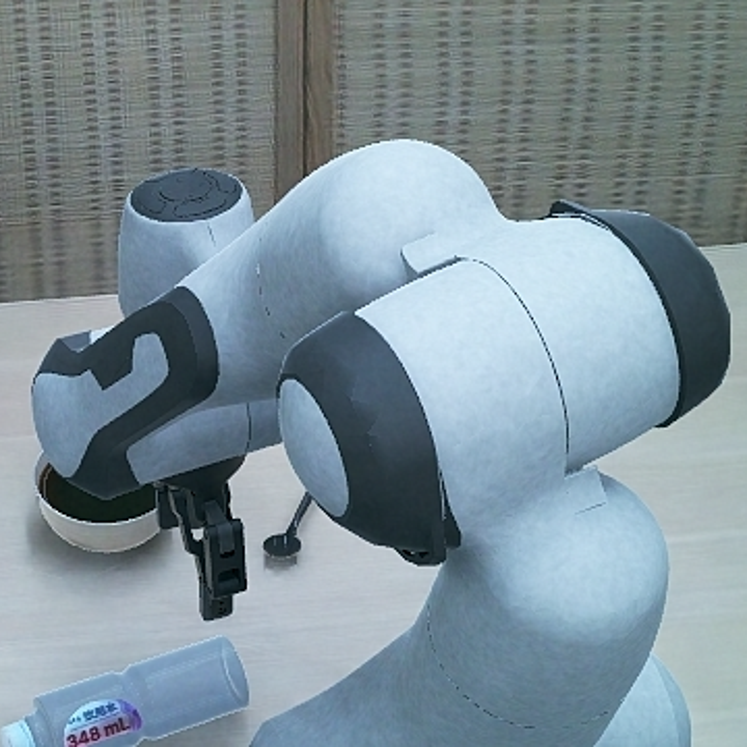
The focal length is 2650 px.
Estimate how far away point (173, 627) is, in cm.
203.4
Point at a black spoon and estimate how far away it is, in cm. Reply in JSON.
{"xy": [281, 542], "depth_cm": 210.1}
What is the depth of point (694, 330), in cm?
120.9
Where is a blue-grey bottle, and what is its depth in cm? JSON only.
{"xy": [127, 704], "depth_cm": 190.5}
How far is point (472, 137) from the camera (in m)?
2.668
